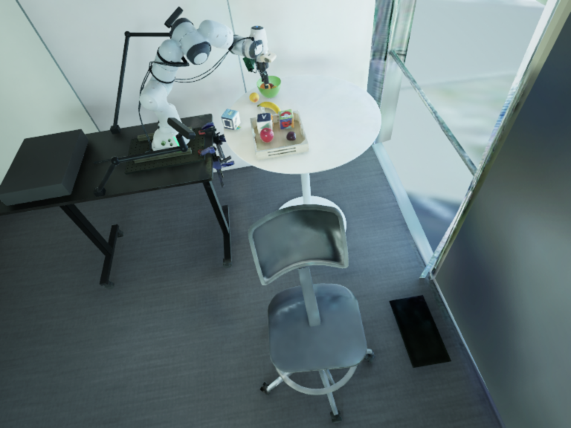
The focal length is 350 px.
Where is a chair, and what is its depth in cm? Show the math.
Pixel: (309, 310)
Endpoints: (292, 387), (344, 286)
Size in the image = sqrt((344 - 292)^2 + (387 - 286)^2) = 114 px
Physical size ≈ 62.5 cm
Depth = focal length * physical size / size in the image = 350 * 62.5 / 114 = 191.9 cm
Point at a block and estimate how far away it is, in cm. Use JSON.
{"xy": [230, 114], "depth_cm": 200.7}
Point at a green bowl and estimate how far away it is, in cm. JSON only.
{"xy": [265, 93], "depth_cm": 216.4}
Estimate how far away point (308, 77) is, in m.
2.33
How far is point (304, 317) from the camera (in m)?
1.82
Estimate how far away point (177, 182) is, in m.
1.92
